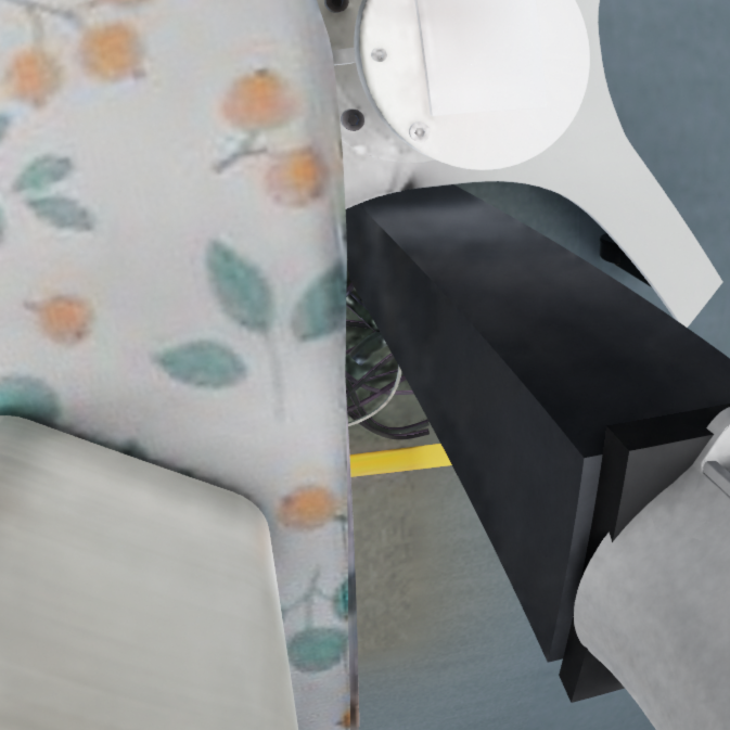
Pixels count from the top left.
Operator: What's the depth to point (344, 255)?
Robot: 24.1 cm
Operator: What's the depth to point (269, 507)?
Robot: 27.9 cm
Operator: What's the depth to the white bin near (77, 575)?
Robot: 18.1 cm
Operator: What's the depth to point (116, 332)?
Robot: 23.6 cm
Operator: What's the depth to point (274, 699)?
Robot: 18.1 cm
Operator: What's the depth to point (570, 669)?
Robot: 35.2 cm
